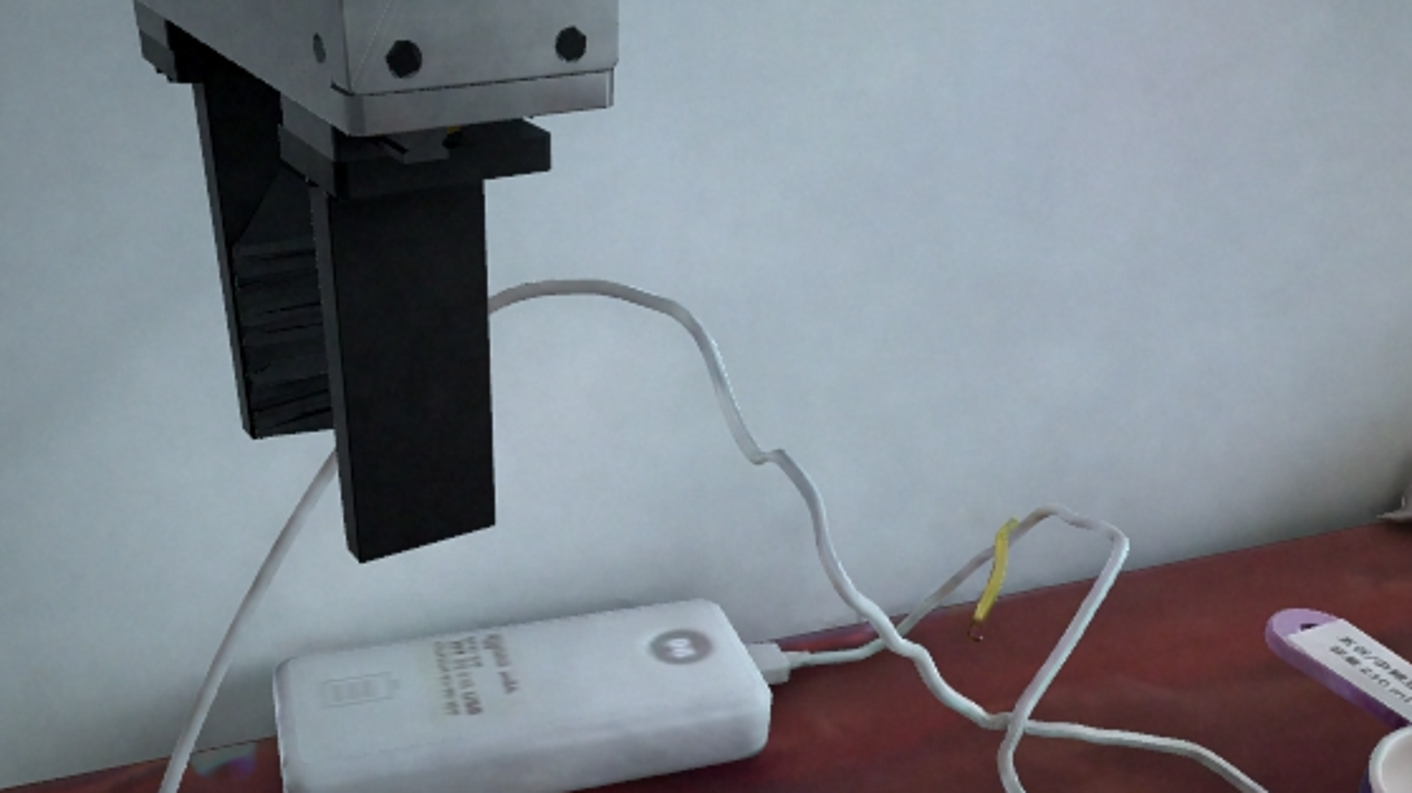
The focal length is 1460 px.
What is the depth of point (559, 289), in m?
0.387
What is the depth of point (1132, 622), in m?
0.571
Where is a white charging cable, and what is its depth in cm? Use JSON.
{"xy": [1014, 723], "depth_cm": 39.8}
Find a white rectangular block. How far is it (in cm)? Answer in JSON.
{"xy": [476, 743], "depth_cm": 43.4}
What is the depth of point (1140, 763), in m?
0.490
